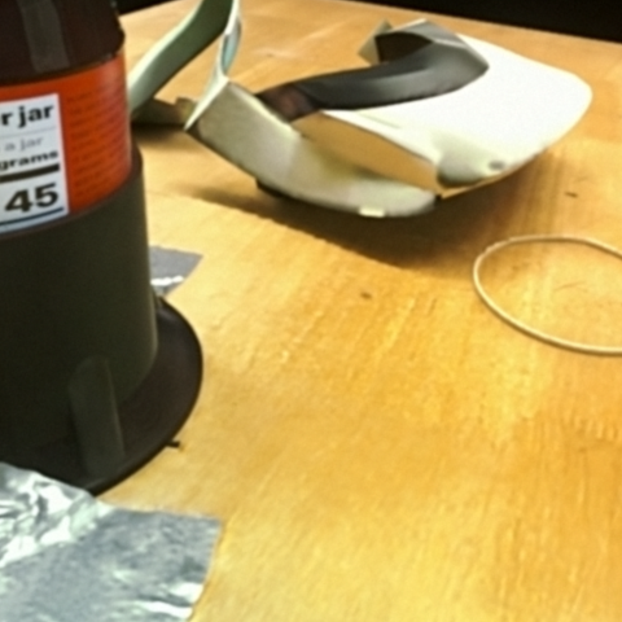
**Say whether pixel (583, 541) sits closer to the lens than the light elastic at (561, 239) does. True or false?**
True

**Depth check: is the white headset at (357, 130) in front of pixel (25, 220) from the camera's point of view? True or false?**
False

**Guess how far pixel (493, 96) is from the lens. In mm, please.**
298 millimeters

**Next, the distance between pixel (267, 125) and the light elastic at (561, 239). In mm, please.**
133 millimeters

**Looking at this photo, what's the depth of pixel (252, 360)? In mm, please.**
245 millimeters

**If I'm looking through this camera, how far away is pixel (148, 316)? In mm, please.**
218 millimeters

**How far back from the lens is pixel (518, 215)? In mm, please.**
337 millimeters

